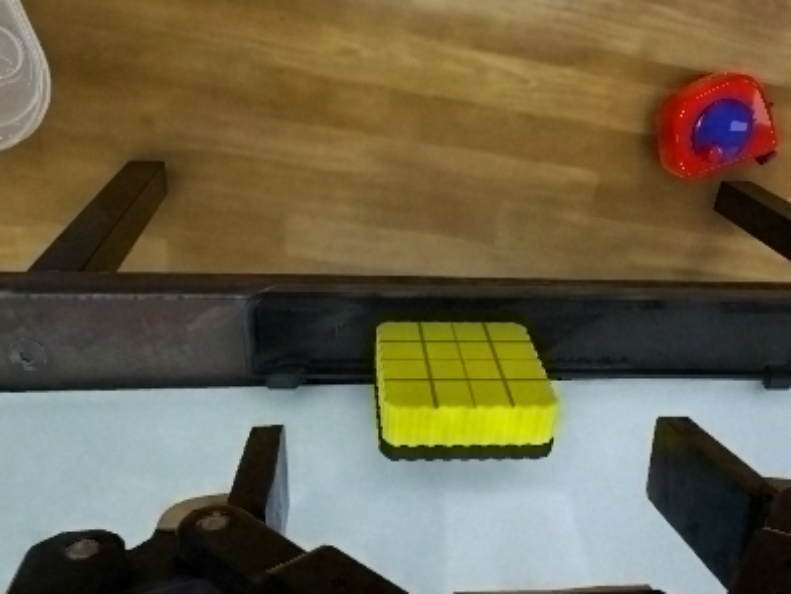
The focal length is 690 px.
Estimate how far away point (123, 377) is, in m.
0.241
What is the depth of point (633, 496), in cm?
23.8
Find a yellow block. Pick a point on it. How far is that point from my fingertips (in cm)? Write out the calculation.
Where the fingertips would meet: at (462, 433), depth ≈ 17.1 cm
Yellow block: at (500, 371), depth ≈ 21.0 cm
Ahead = object depth − fingertip depth = 21.0 − 17.1 = 3.9 cm
Right of the fingertips ≈ 1.5 cm
Down from the fingertips ≈ -1.5 cm
Distance = √(ahead² + right² + down²) = √(3.9² + 1.5² + (-1.5)²) = 4.4 cm
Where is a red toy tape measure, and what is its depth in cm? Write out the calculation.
Location: (697, 115)
Opposite edges: (706, 76), (723, 168)
Size in the image = √((723 − 706)² + (168 − 76)²) = 94 px
True size ≈ 5.1 cm
Depth = focal length × true size ÷ size in the image = 690 × 5.1 ÷ 94 = 37.4 cm
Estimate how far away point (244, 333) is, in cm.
22.5
